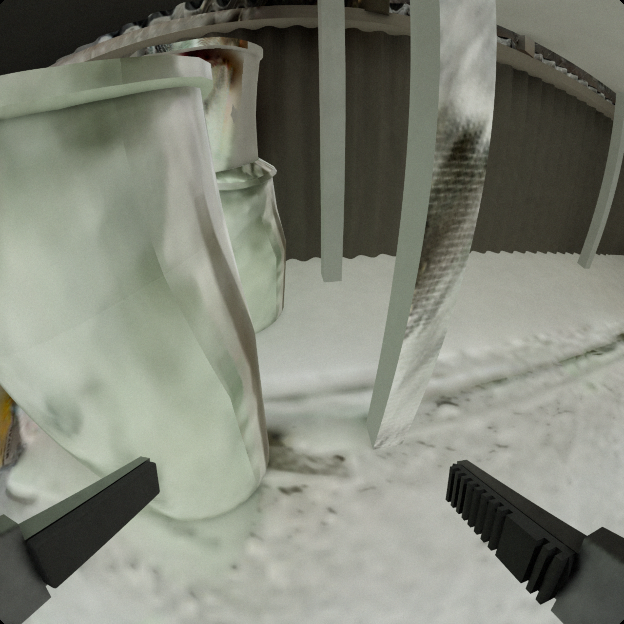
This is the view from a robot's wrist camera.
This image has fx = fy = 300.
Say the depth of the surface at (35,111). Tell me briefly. It's 0.071 meters away.
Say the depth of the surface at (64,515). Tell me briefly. I'd say 0.038 meters.
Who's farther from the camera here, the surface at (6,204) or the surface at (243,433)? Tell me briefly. The surface at (243,433) is farther.
